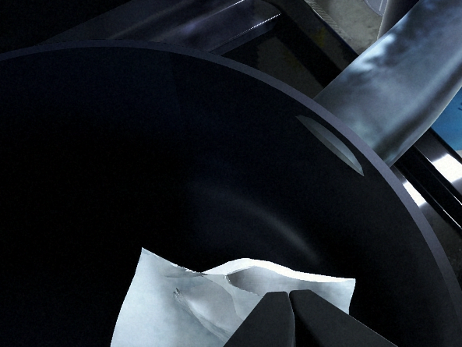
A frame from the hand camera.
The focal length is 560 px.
Q1. The spot at (x=130, y=197) — left of the gripper or not? Answer yes or no.
A1. Yes

Q2. Going 60 mm along the direction the fingers point: short of the spot at (x=130, y=197) still? Answer yes or no.
A2. Yes

Q3. Is the gripper pointing at the spot at (x=372, y=219) tightly enough, meaning within 50 mm? Answer yes or no.
A3. Yes

Q4. Which way should I jog the tool to line it up with the spot at (x=376, y=84), left or right?
A4. right

Q5. Quick check: fingertips to the spot at (x=376, y=84), along the approach axis, how far, in millimeters?
A5. 65

Q6. How much does the wrist need to advance for the fingertips to be even with the spot at (x=372, y=219), in millimeters?
A6. 60

